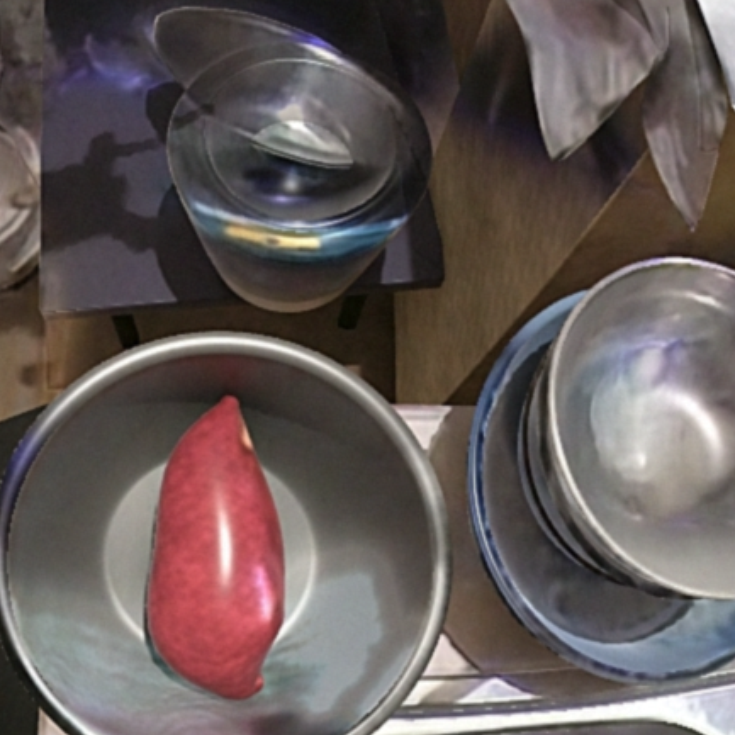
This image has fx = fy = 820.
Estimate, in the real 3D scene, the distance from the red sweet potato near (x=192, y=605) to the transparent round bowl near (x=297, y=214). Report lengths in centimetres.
I get 68.8 cm.

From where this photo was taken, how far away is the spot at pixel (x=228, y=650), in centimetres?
23.8 cm, roughly.

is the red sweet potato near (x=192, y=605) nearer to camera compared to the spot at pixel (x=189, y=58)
yes

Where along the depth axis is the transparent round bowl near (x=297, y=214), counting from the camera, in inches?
Its depth is about 34.8 in.

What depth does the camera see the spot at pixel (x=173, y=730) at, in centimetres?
The camera is 24.0 cm from the spot at pixel (x=173, y=730).

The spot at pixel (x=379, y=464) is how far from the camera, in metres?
Around 0.267 m.

